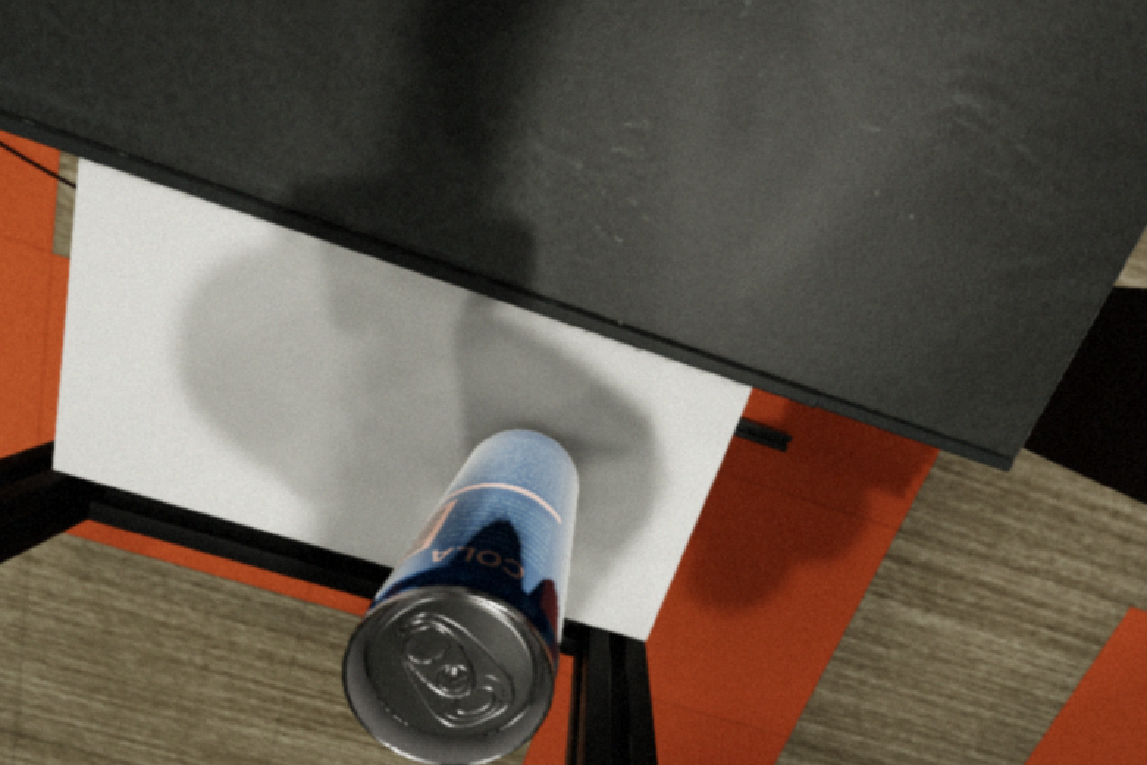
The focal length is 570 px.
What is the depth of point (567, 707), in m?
1.145
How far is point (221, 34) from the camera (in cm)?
21.2
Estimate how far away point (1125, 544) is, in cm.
105.5
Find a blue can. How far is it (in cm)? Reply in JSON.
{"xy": [432, 687], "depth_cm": 14.1}
